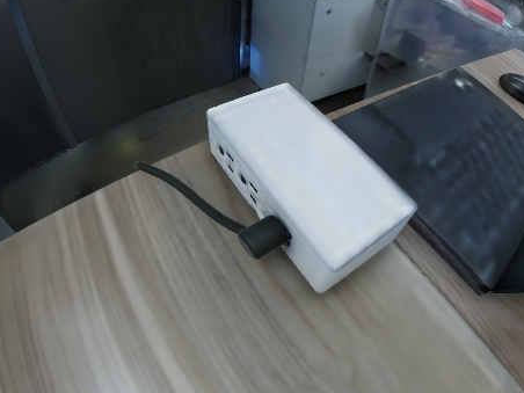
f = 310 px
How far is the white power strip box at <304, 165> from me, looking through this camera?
About 18.7 cm.
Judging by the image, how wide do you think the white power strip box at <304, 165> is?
About 8.0 cm.
